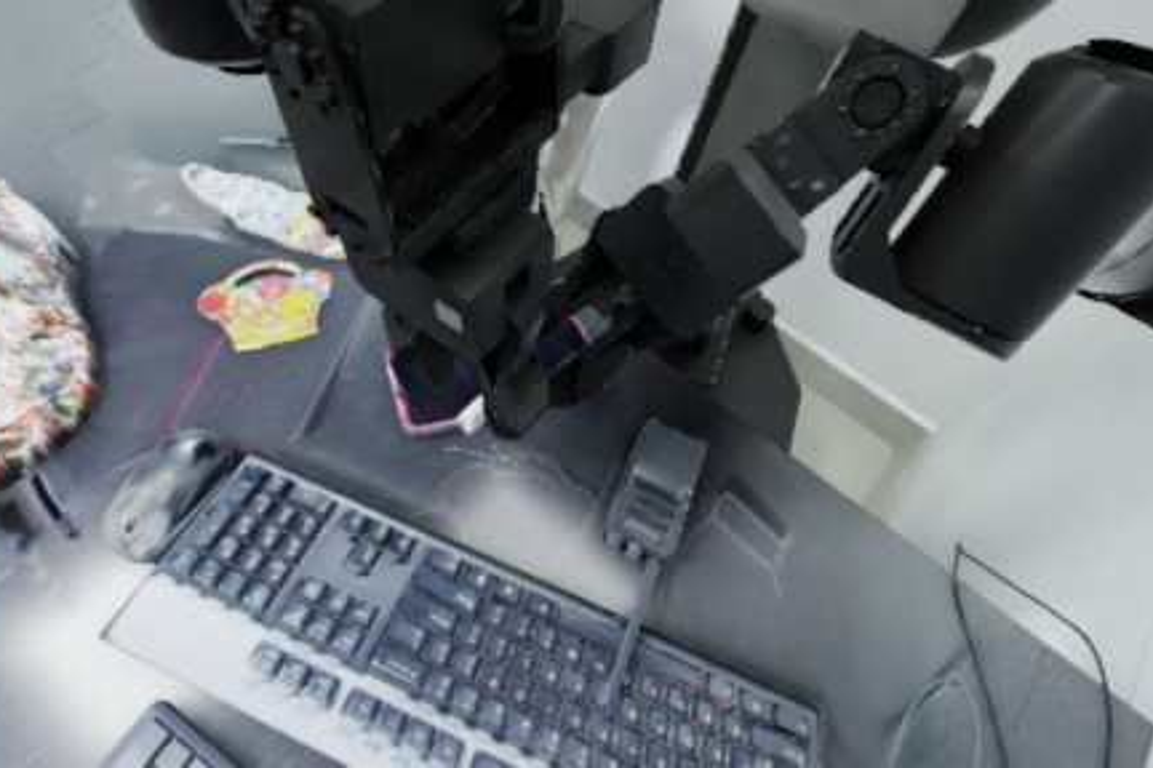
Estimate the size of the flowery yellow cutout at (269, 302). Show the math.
Actual span: about 11.0 cm
Edges: (206, 317), (330, 289)
Span in pixels = sqrt((330 - 206)^2 + (317 - 289)^2) = 127 px
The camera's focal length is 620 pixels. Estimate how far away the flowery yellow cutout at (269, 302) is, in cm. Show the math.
Distance from the camera = focal length * actual span / span in pixels = 620 * 11.0 / 127 = 53.7 cm
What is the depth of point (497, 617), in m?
0.43
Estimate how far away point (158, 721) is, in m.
0.40
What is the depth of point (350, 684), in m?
0.40
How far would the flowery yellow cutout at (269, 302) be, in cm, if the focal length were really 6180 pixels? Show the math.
Distance from the camera = focal length * actual span / span in pixels = 6180 * 11.0 / 127 = 535.3 cm
